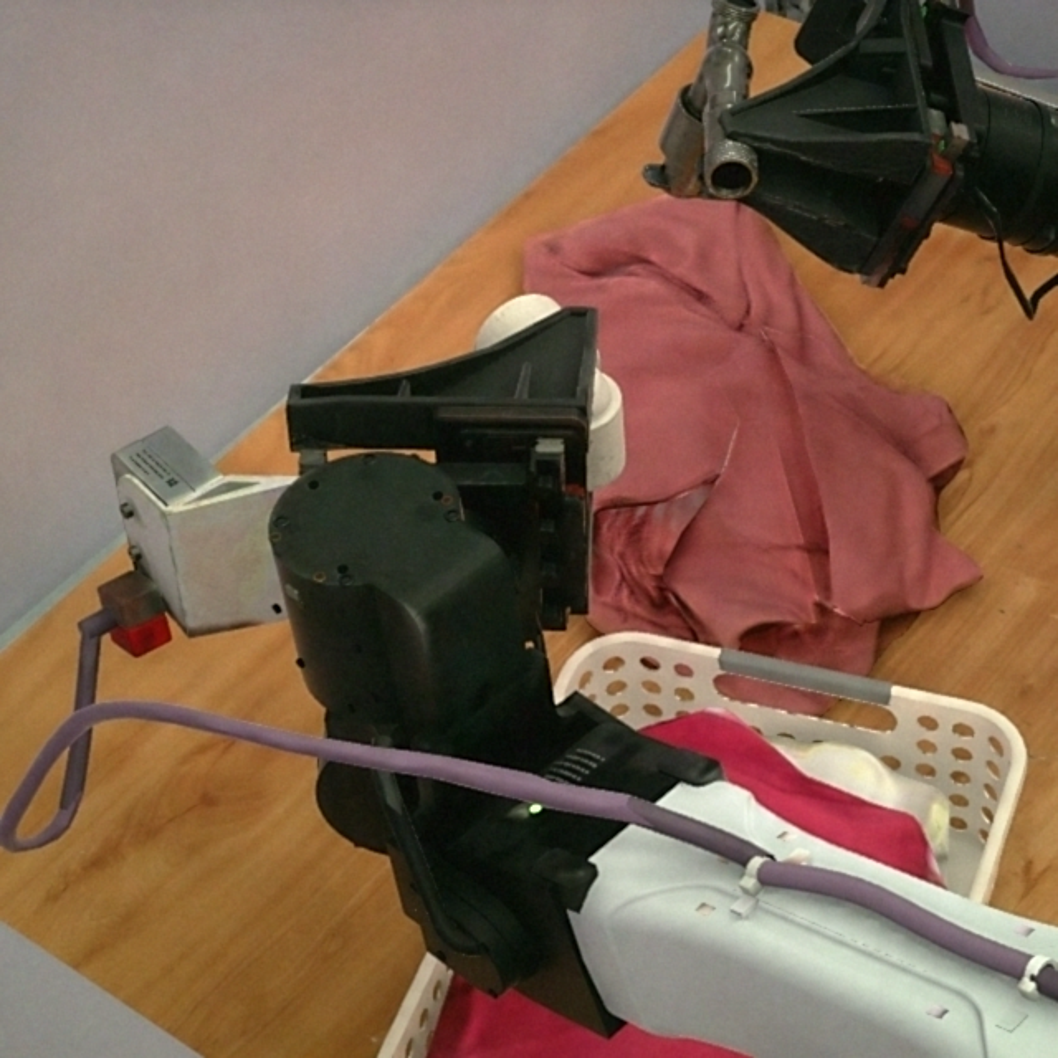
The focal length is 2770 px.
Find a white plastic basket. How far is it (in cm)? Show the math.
Position in the image: (964, 875)
Edges: (621, 633), (1011, 819)
Apparent size = sqrt((1011 - 621)**2 + (819 - 633)**2) = 432 px
True size ~ 20.0 cm
Distance = focal length * true size / apparent size = 2770 * 20.0 / 432 = 128.2 cm
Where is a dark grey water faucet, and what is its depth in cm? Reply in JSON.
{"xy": [729, 53], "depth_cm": 108.8}
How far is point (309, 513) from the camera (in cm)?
80.8
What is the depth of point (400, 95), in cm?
154.0
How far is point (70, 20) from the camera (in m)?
1.31
